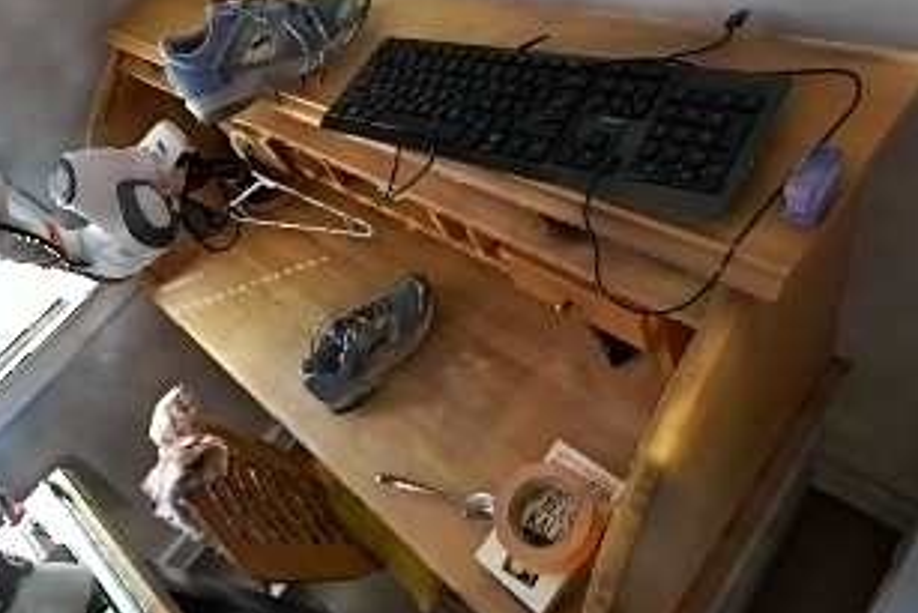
<question>Which one is less deep in the scene, the wooden chair @ (297,548) or the white book @ (542,590)? Return JSON.</question>
<answer>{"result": "white book"}</answer>
<question>Would you mind estimating how wide the orange tape roll @ (512,500) is in centimeters? Roughly is fine. Return JSON.</question>
<answer>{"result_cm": 12}</answer>
<question>How far is the cloth @ (180,456) from where the picture was taken in centimeters? Roughly is fine. Return JSON.</question>
<answer>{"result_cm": 95}</answer>
<question>how far the cloth @ (180,456) from the wooden chair @ (297,548)
Give it in centimeters. Roughly is fine. Return JSON.</question>
<answer>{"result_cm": 24}</answer>
<question>So how far is the white book @ (542,590) from the orange tape roll @ (512,500) in centimeters? Roughly is fine. Return JSON.</question>
<answer>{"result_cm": 10}</answer>
